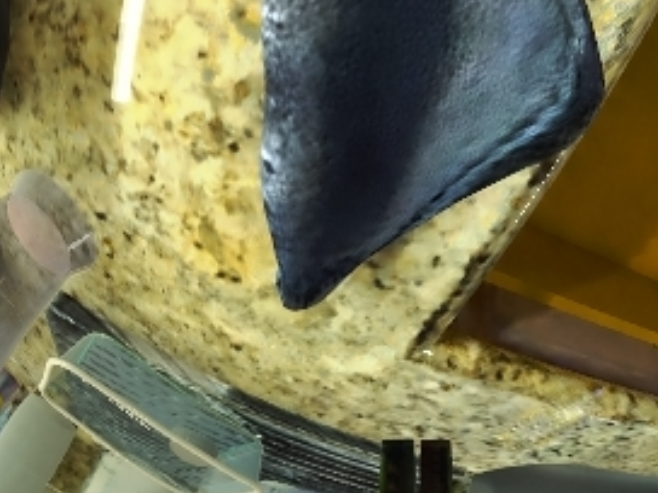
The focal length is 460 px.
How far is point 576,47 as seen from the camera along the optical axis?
145mm

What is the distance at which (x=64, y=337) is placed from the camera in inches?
15.65

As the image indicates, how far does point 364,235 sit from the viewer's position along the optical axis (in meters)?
0.210

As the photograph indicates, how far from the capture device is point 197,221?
262 mm

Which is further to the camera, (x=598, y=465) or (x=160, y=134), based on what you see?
(x=598, y=465)

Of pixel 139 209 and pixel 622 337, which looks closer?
pixel 139 209

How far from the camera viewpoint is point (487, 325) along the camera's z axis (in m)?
0.348

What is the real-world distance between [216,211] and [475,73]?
15.9 centimetres

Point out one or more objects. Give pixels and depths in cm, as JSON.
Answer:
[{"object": "whitish bottle", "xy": [42, 433], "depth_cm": 48.4}, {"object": "clear food container", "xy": [122, 424], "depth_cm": 43.5}, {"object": "blue cloth", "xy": [364, 39], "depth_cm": 14.3}]

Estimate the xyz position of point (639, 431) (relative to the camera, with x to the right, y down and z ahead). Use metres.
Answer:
(0.237, 0.162, 0.291)

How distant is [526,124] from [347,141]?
73 millimetres

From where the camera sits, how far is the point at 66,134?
25.5cm

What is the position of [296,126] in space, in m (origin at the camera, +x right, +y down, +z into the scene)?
(-0.012, -0.042, 0.159)

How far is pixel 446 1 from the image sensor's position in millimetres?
137

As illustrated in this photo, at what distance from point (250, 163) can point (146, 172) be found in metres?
0.072

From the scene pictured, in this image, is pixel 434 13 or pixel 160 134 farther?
pixel 160 134

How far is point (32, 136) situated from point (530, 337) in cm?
39.8

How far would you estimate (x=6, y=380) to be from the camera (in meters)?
0.606
